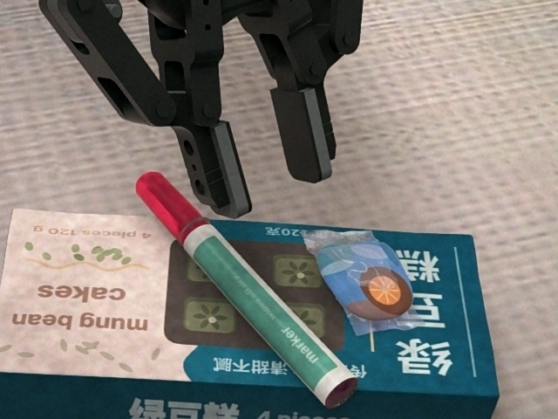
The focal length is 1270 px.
The small blue packet near (378, 271) closer than 22 cm to the lens? Return a boolean. Answer: false
So how far is the small blue packet near (378, 271) from pixel (227, 412)? (in cm) Answer: 8.8
Need depth of pixel (310, 387) from the camera. (in cm) Answer: 50.4
How far away from the viewer does pixel (124, 371) sit? (in cm) Answer: 51.0
